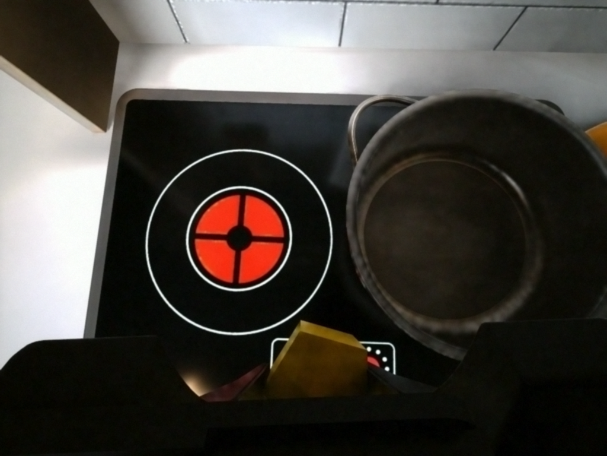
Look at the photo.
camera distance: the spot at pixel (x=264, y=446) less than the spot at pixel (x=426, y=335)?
Yep.
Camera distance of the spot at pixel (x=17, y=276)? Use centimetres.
21.2 centimetres, roughly.
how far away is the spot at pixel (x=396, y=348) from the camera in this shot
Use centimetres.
The camera is 19.8 centimetres from the spot at pixel (x=396, y=348).
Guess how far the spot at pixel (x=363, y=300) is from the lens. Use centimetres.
I'd say 20.3 centimetres.
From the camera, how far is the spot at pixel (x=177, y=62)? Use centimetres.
23.6 centimetres or so.
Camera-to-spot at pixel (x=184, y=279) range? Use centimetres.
It's about 20.7 centimetres away.
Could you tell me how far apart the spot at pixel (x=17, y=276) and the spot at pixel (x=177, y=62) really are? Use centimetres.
That's roughly 16.2 centimetres.
